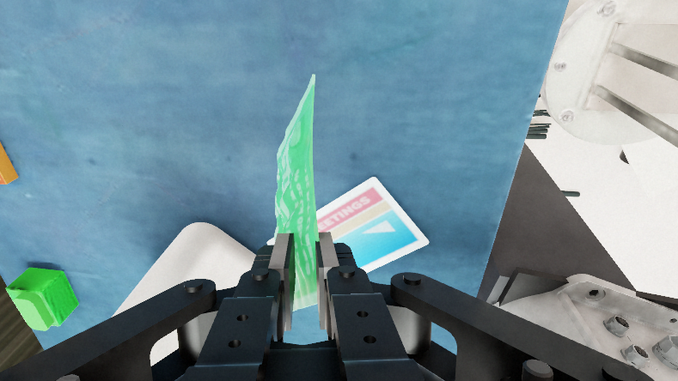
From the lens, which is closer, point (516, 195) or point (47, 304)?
point (47, 304)

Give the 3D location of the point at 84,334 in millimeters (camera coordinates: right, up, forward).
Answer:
(-58, -33, 82)

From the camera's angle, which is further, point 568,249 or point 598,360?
point 568,249

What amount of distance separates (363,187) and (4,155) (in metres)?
0.378

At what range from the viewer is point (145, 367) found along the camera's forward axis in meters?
0.086

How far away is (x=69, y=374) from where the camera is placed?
70 mm

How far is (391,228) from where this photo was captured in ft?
1.216

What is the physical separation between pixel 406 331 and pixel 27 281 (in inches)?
21.10

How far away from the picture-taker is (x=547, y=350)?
81 mm

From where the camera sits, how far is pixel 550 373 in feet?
0.244

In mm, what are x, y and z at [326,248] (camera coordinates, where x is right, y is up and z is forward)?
(-5, -21, 136)

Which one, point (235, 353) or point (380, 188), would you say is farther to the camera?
point (380, 188)

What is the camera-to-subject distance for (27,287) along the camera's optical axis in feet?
1.435

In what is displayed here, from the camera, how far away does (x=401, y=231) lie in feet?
1.217

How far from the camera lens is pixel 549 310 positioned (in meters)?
0.373

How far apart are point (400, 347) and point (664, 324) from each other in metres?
0.444
